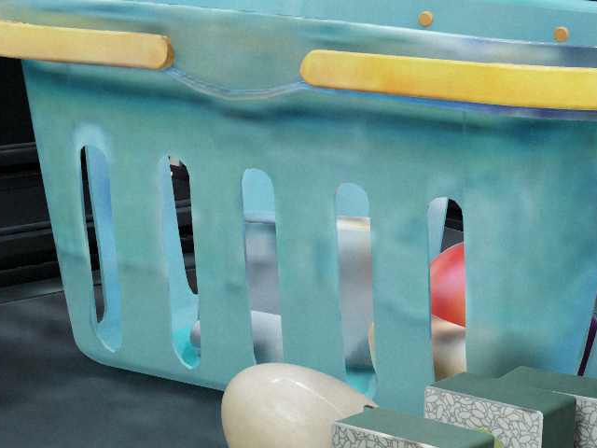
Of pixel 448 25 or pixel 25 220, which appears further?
pixel 25 220

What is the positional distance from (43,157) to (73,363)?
0.248ft

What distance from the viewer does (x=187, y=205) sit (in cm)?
90.5

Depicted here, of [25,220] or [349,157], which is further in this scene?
[25,220]

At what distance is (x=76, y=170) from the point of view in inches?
25.87

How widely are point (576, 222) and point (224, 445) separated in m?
0.128

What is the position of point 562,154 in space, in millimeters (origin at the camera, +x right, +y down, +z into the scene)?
(76, -20, 570)

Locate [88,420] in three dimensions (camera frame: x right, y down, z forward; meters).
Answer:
(-0.066, 0.062, 0.628)

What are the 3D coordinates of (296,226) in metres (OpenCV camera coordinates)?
(-0.001, 0.001, 0.616)

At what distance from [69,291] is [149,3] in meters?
0.119

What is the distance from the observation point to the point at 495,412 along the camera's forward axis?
21.05 inches

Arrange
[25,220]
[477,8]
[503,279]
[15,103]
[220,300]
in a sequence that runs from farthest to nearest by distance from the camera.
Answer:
[15,103], [25,220], [477,8], [220,300], [503,279]

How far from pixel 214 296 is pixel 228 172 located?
0.146 ft

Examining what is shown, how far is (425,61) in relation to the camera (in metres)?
0.557

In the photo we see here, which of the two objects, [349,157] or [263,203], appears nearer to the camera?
[349,157]

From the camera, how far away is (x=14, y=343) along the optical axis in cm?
71.6

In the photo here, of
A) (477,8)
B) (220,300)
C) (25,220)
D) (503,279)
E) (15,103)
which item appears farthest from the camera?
(15,103)

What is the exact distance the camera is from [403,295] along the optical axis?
60.4cm

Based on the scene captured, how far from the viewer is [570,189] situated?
57.5 cm

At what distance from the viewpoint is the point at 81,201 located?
660mm

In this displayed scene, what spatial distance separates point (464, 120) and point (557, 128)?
27mm

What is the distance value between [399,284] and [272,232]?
95mm

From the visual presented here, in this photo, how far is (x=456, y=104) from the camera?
1.833 feet
